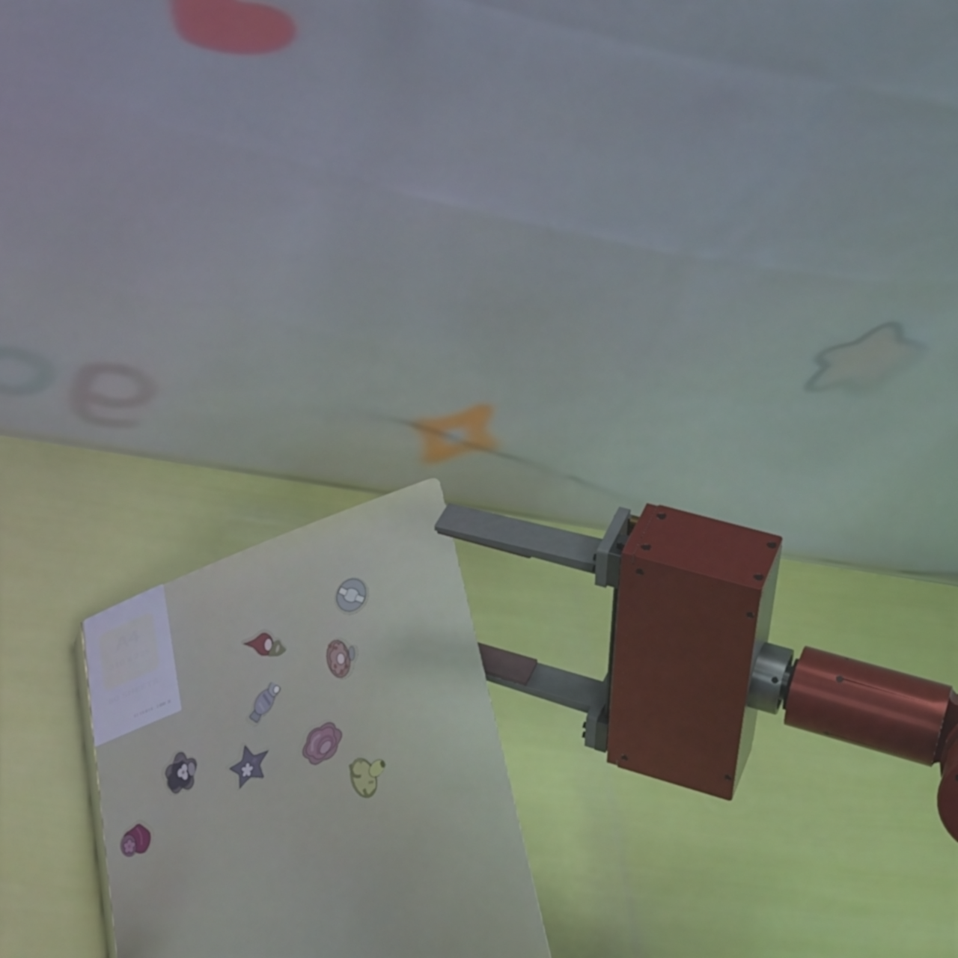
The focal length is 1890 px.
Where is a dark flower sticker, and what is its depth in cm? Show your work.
Pixel: (185, 768)
Edges: (168, 793), (189, 755)
Apparent size = √((189 − 168)² + (793 − 755)²) = 43 px
Actual size ≈ 2.5 cm
Distance = focal length × actual size ÷ apparent size = 1890 × 2.5 ÷ 43 = 109.9 cm
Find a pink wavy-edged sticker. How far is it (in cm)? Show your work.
Pixel: (327, 740)
Edges: (303, 759), (337, 725)
Apparent size = √((337 − 303)² + (759 − 725)²) = 48 px
Actual size ≈ 2.7 cm
Distance = focal length × actual size ÷ apparent size = 1890 × 2.7 ÷ 48 = 106.3 cm
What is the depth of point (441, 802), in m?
1.026
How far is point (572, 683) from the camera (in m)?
1.066
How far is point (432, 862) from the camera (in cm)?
101.0
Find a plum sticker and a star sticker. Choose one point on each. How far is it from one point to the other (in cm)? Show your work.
Plum sticker: at (137, 831), depth ≈ 109.7 cm
Star sticker: at (254, 760), depth ≈ 108.6 cm
Gap in the image plane ≈ 8.2 cm
Depth gap = 109.7 − 108.6 = 1.1 cm
Total distance = √(gap in the image plane² + depth gap²) = √(8.2² + 1.1²) = 8.3 cm
